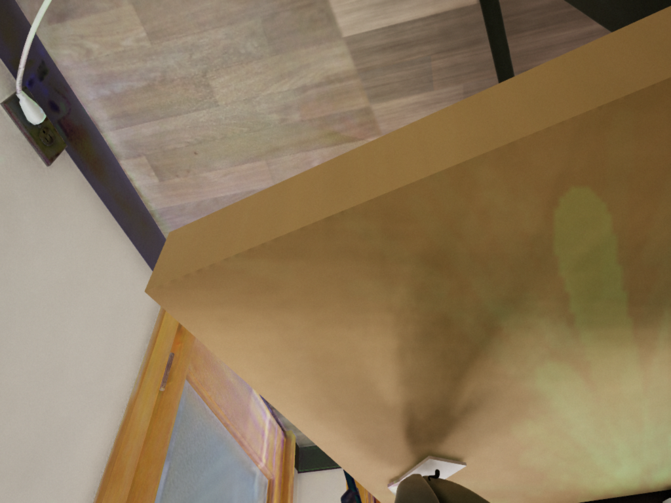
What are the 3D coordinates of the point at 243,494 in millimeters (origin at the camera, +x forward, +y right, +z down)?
(1347, -272, 719)

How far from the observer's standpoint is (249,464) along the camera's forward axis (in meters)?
1.429

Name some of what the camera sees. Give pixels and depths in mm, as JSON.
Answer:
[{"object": "white power plug", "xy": [30, 112], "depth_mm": 723}]

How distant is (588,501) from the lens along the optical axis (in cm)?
17.5

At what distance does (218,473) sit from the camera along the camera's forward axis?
1.216m

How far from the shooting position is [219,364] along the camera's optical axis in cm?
130.3

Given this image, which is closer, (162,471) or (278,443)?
(162,471)

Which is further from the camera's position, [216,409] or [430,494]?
[216,409]

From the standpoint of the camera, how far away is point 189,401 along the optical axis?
1133 mm

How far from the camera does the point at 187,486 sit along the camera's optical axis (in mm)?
1052

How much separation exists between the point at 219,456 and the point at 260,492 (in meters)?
0.334

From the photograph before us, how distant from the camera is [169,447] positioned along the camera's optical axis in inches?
39.73

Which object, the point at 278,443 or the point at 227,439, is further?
the point at 278,443

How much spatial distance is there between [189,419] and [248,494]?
43.4 cm

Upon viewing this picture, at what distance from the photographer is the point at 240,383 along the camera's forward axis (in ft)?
4.712

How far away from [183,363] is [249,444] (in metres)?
0.467

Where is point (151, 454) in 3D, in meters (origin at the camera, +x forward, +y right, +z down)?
(0.913, -0.369, 0.406)

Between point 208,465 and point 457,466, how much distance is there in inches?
46.74
